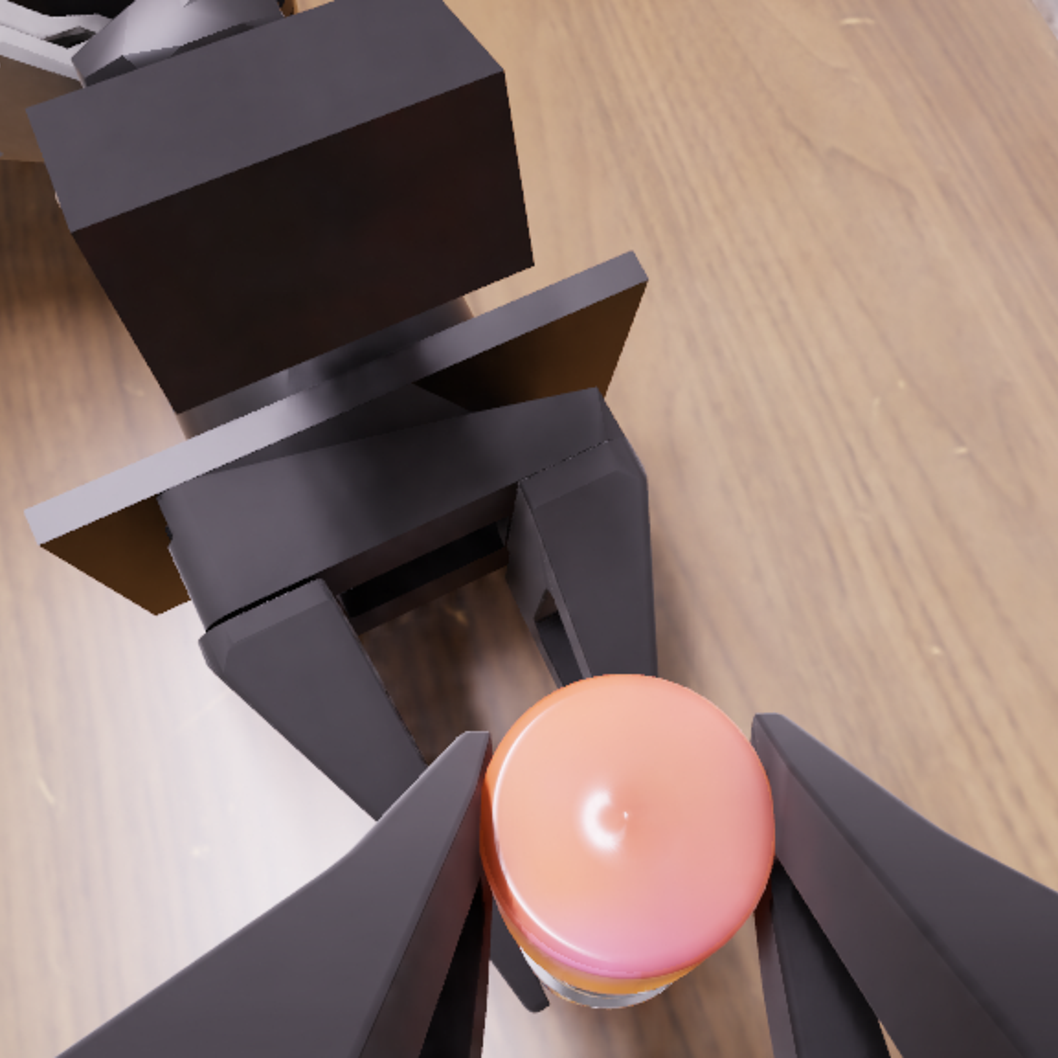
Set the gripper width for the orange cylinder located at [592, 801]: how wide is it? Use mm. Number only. 26
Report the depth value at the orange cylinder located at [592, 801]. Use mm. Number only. 97
